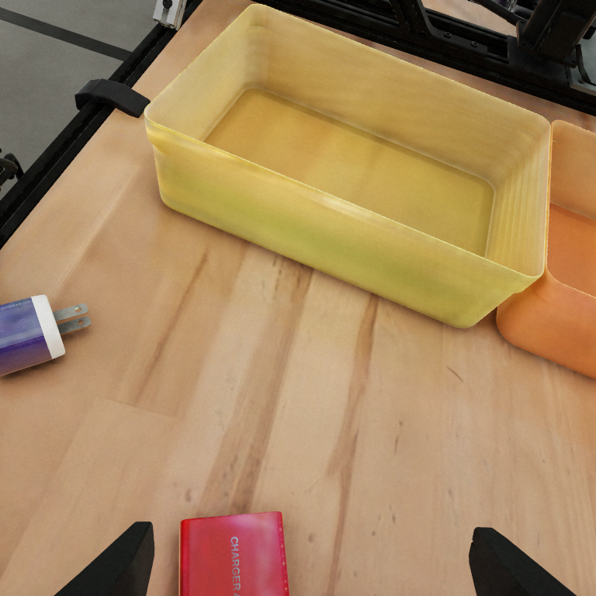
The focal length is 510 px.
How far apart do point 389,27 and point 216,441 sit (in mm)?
467

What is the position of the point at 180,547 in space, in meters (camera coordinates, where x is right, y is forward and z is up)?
(-0.049, 0.210, -0.103)

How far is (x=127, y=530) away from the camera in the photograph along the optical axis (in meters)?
0.118

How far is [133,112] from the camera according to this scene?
0.389m

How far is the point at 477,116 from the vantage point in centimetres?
40.4

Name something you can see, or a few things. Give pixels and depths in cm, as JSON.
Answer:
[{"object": "yellow bin", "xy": [397, 135], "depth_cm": 43.8}]

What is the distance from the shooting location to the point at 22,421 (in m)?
0.248

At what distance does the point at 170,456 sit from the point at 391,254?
168 mm

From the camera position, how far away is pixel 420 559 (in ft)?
0.822

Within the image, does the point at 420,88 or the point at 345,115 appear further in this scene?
the point at 345,115

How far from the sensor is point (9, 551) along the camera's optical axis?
0.217 meters

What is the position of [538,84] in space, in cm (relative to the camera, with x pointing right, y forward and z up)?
(26.0, 54.7, 23.0)

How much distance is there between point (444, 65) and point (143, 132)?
34.3 cm

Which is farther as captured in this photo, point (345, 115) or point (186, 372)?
point (345, 115)

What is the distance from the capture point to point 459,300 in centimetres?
31.6

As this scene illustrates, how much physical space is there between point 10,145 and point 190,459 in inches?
60.66

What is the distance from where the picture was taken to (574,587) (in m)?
0.259

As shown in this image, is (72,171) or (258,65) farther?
(258,65)
